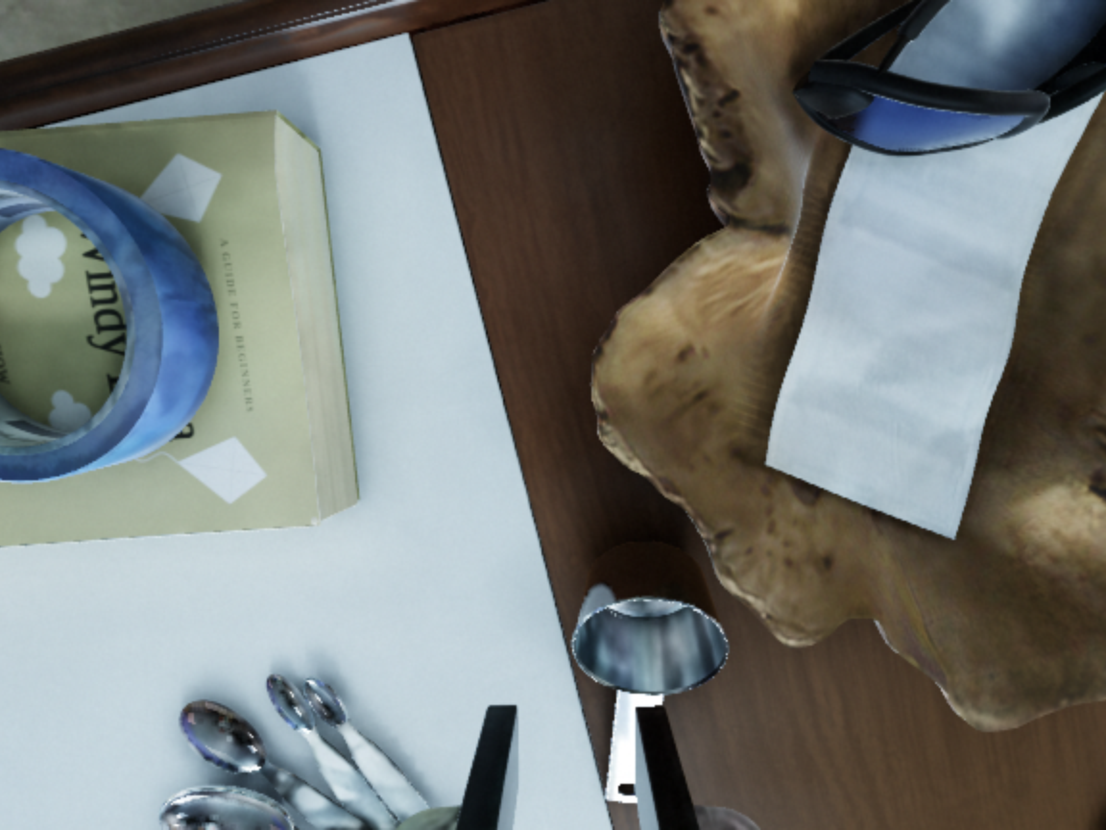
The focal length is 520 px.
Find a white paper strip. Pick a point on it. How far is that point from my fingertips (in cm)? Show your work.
Where the fingertips would meet: at (575, 741), depth ≈ 12.5 cm
White paper strip: at (939, 258), depth ≈ 19.1 cm
Forward = object depth - fingertip depth = 19.1 - 12.5 = 6.6 cm
Right of the fingertips ≈ 13.5 cm
Down from the fingertips ≈ -13.6 cm
Total distance = √(forward² + right² + down²) = √(6.6² + 13.5² + (-13.6)²) = 20.3 cm
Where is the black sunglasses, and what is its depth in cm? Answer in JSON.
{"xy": [841, 98], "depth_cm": 15.9}
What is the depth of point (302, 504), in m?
0.18
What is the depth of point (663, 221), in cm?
20.4
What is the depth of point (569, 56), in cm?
19.8
